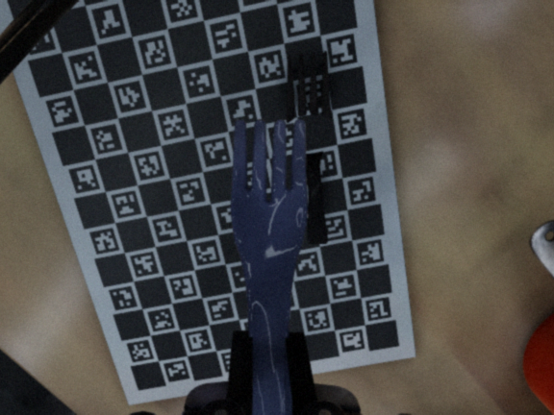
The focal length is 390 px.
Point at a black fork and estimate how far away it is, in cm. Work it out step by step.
Pixel: (313, 164)
Endpoints: (312, 152), (317, 243)
Size in the image = √((317 − 312)² + (243 − 152)²) = 91 px
True size ≈ 5.6 cm
Distance = focal length × true size ÷ size in the image = 390 × 5.6 ÷ 91 = 24.0 cm
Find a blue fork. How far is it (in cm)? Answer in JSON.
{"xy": [254, 222], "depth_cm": 13.4}
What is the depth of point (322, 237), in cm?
23.9
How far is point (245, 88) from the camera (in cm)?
21.8
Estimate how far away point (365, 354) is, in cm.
26.1
